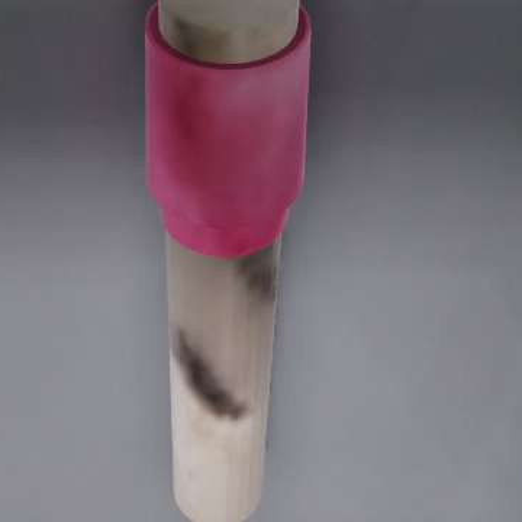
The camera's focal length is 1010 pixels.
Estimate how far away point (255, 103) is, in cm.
10.1
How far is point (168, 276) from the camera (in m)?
0.129
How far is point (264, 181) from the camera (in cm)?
10.9
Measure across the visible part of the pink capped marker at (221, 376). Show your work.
Real size: about 1.4 cm
Endpoints: (170, 376), (271, 376)
Size in pixels = 271 - 170 = 101 px
